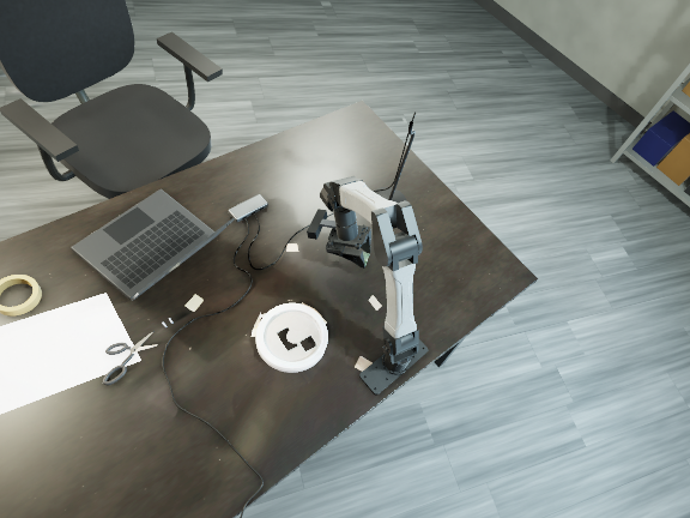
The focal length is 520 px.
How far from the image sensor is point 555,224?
108.11 inches

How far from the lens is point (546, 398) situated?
7.189ft

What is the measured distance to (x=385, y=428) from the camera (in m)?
2.027

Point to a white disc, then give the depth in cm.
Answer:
[292, 361], 132.3 cm

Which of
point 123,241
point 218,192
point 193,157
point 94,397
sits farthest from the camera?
point 193,157

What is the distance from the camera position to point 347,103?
2.994m

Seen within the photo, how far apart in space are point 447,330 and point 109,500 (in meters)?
0.891

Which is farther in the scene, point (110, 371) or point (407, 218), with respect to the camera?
point (110, 371)

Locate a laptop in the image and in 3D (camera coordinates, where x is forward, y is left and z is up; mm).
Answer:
[162,244], at (1449, 486, 40)

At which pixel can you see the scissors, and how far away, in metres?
(110,372), 1.257 metres

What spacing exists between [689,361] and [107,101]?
280.9cm

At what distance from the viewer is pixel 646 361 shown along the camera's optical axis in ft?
7.765

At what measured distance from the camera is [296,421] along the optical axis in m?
1.263

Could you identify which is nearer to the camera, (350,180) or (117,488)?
(117,488)

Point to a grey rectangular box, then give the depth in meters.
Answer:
(240, 214), 1.541 meters

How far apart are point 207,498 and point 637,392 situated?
1974mm

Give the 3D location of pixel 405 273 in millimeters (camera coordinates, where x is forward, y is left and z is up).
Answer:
(1165, -136, -33)

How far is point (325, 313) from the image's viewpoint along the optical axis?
1428mm

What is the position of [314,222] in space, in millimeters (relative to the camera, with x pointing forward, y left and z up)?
(1433, 81, 99)

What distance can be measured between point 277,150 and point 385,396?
2.834ft

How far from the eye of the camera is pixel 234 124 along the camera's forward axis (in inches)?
108.95
